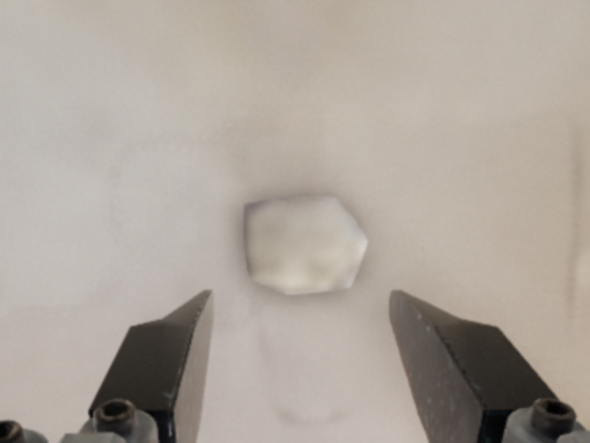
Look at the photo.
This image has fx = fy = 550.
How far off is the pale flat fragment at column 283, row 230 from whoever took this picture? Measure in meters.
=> approximately 0.161 m
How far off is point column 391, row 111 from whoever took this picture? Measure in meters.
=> approximately 0.163 m
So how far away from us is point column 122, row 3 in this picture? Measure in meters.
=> approximately 0.156 m
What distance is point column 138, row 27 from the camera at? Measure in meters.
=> approximately 0.157 m
